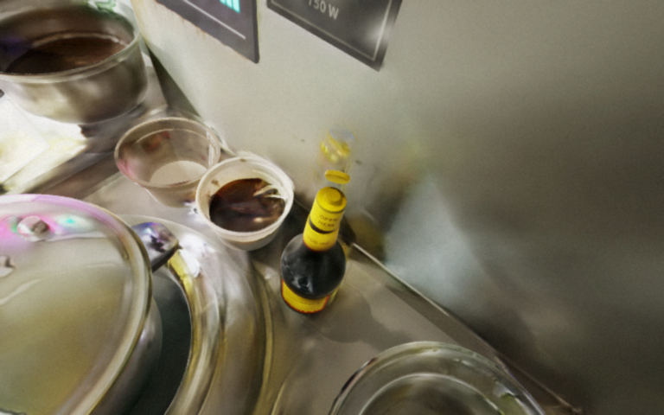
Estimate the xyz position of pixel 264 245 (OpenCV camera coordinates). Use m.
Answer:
(-0.115, 0.065, 0.544)

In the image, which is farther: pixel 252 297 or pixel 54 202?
pixel 252 297

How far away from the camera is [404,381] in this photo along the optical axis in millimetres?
439

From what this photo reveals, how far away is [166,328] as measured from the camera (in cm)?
45.6

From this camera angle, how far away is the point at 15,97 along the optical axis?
515mm

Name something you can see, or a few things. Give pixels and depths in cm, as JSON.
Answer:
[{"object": "dark sauce bottle", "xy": [302, 284], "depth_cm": 39.4}, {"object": "clear small tub", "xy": [149, 157], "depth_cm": 57.8}]

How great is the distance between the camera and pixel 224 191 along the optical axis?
1.771 ft

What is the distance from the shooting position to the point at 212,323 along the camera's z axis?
40.0 cm

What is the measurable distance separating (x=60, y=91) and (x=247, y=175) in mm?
314

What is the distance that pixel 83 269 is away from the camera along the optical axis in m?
0.29

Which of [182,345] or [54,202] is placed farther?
[182,345]

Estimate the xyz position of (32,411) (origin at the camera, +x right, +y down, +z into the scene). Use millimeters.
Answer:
(-217, 148, 229)

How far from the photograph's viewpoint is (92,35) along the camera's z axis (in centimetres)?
64.3

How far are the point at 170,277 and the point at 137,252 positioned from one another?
0.18 m

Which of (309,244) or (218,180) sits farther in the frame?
(218,180)

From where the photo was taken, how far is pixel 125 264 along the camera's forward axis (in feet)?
1.01

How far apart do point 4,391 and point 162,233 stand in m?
0.17

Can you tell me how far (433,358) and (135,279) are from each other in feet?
1.22
